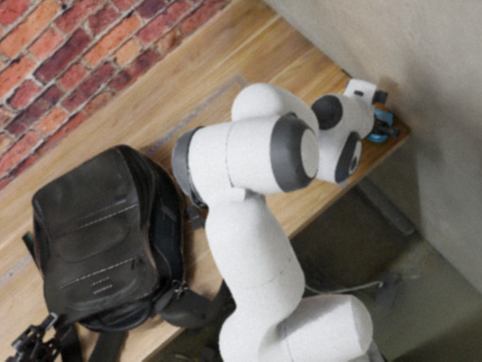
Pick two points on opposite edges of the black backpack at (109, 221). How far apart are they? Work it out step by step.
Physical size ≈ 43.0 cm
Opposite edges: (88, 159), (144, 322)
Size in the image = sqrt((144 - 88)^2 + (322 - 159)^2) = 172 px
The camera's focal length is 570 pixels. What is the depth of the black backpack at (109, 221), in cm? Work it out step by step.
Distance from the camera = focal length * physical size / size in the image = 570 * 43.0 / 172 = 142.5 cm
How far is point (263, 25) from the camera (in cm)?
171.5
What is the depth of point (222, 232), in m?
0.76
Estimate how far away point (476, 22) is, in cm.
83.4
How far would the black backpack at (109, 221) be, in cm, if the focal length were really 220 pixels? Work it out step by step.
Distance from the camera = focal length * physical size / size in the image = 220 * 43.0 / 172 = 55.0 cm
